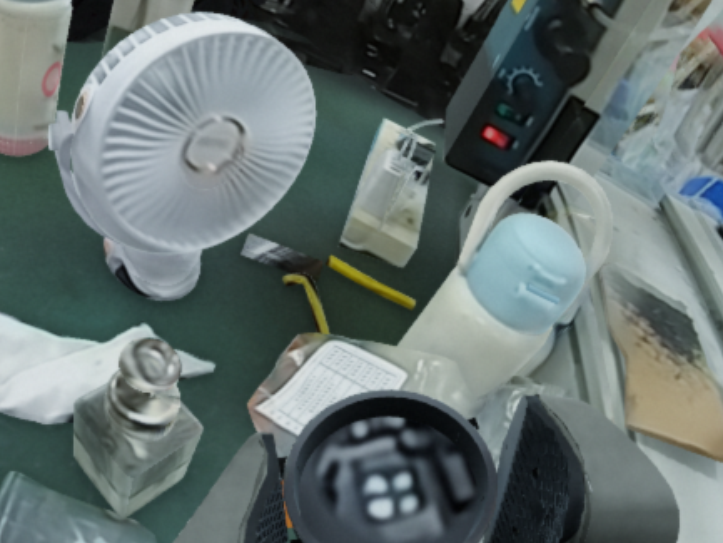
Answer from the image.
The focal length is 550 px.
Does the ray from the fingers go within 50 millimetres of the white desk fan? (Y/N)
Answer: N.
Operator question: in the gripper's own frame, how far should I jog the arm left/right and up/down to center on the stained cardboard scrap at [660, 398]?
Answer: Right by 166 millimetres and down by 109 millimetres.
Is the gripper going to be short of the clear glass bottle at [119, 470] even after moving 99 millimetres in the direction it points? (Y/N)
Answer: N.
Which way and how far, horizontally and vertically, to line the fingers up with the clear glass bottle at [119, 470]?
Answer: Left by 114 millimetres and down by 101 millimetres.
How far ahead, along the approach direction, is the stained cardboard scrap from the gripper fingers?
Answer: 119 millimetres.
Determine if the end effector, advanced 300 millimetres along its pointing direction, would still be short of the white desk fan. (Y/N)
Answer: N.
